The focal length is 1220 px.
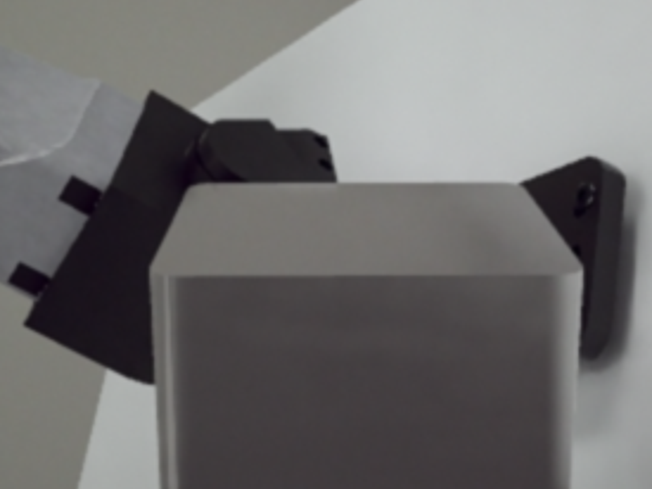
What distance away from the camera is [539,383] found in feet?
0.544

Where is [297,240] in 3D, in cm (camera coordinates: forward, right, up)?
(17.9, -0.4, 0.1)

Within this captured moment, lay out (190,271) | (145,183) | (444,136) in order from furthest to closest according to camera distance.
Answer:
(444,136) > (145,183) > (190,271)

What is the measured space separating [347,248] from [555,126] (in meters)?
0.313

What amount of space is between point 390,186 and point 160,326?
65mm

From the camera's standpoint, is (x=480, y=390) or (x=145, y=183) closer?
(x=480, y=390)

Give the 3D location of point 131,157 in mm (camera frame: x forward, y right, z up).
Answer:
(382, -61, 27)

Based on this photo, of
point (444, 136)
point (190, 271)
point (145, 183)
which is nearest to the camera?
point (190, 271)

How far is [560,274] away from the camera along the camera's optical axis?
0.162 metres

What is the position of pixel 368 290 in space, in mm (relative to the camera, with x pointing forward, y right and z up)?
(162, 6, -6)

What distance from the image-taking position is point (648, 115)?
0.428m

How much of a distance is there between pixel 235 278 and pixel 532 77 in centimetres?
35.7

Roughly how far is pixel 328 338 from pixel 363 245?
18mm

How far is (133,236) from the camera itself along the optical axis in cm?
37.6

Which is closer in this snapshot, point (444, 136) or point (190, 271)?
point (190, 271)

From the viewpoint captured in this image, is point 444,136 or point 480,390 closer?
point 480,390

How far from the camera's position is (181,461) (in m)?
0.169

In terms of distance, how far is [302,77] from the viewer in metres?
0.703

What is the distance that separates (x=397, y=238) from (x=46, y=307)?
238 millimetres

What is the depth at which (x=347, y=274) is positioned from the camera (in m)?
0.162

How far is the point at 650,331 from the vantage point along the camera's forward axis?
392 millimetres

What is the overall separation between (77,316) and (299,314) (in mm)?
246

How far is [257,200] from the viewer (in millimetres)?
205
